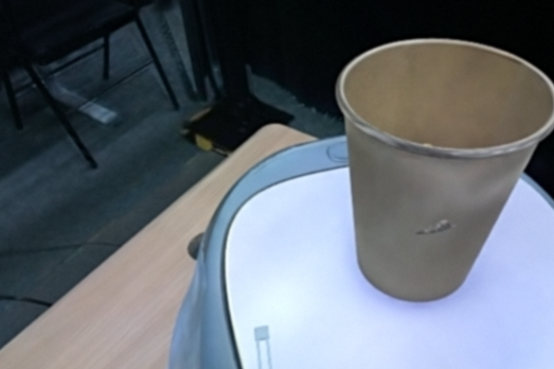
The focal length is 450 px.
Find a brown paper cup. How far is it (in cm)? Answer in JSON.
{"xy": [396, 102], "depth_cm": 17.8}
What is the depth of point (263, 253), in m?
0.208
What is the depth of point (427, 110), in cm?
18.2
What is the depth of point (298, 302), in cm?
19.0
